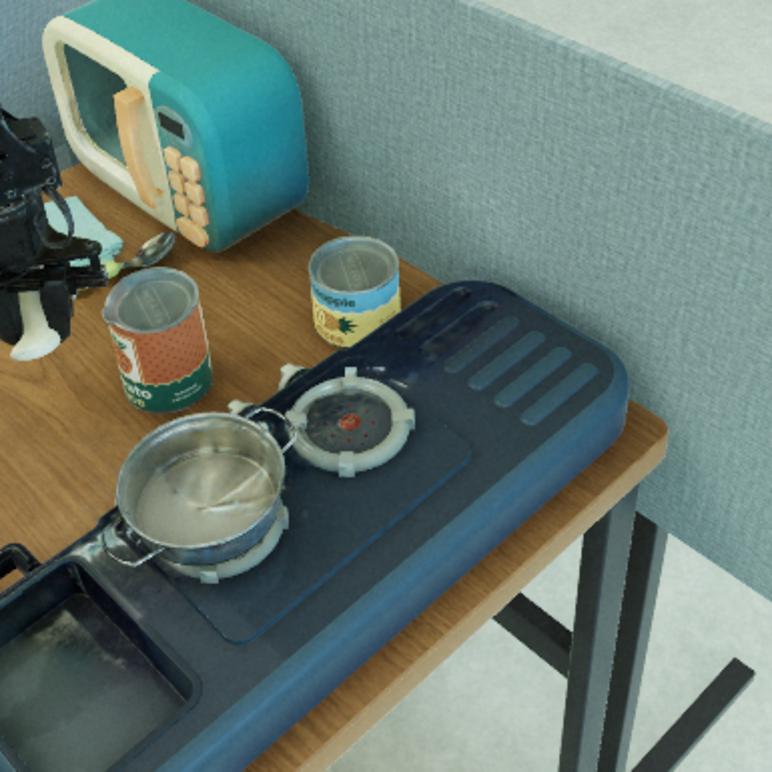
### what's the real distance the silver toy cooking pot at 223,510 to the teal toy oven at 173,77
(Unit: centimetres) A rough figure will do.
approx 36 cm

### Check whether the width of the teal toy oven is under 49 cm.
yes

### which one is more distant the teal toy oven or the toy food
the teal toy oven

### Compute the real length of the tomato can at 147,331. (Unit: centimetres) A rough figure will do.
Roughly 10 cm.

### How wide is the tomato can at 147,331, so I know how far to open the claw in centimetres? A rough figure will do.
Roughly 6 cm.

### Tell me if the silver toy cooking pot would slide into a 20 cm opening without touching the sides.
yes

